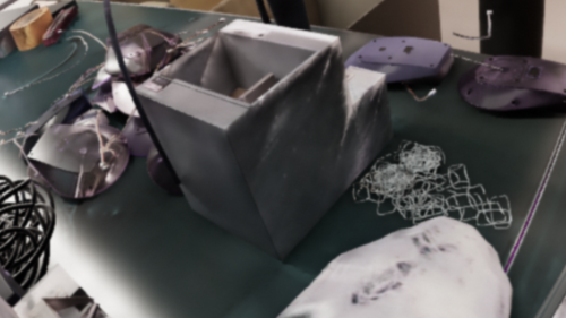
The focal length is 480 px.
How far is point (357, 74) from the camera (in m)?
0.46
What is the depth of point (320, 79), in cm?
37.4
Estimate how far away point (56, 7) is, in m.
1.07
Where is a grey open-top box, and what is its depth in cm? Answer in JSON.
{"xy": [310, 120], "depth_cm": 37.7}
